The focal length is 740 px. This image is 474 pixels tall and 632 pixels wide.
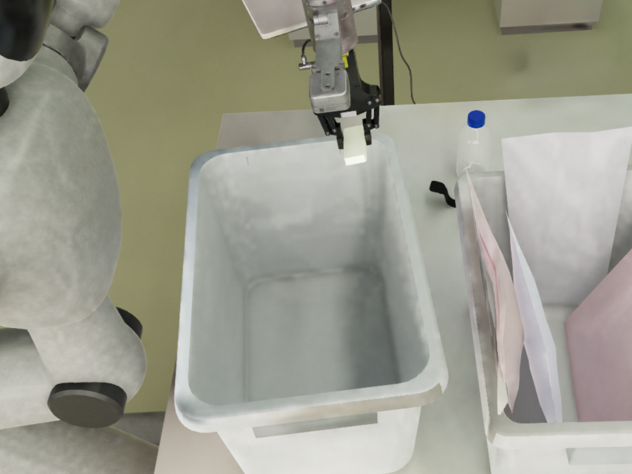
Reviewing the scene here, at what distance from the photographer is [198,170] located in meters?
1.05

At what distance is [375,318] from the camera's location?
116.4cm

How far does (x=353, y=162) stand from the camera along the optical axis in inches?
38.19

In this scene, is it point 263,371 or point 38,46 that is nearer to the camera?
point 38,46

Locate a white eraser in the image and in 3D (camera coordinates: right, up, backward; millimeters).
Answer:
(358, 141), at (58, 128, -990)

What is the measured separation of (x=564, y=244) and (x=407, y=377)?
302 mm

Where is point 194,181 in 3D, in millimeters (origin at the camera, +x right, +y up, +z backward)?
(-169, 77, -1030)

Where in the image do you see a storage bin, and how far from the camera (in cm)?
[278,243], 118.9 cm

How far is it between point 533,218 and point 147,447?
834 mm

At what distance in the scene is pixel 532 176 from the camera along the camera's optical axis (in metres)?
0.99

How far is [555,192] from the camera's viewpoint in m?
1.00

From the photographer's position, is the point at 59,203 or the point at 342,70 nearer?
the point at 59,203

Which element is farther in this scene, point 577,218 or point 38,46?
point 577,218

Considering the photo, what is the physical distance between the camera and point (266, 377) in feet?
3.65

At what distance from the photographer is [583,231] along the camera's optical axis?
40.95 inches

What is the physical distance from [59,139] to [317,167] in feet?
1.39

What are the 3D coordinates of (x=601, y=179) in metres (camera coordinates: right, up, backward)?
(0.391, 0.078, -0.995)

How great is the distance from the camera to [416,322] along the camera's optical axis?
2.863ft

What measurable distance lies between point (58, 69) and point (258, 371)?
0.52 metres
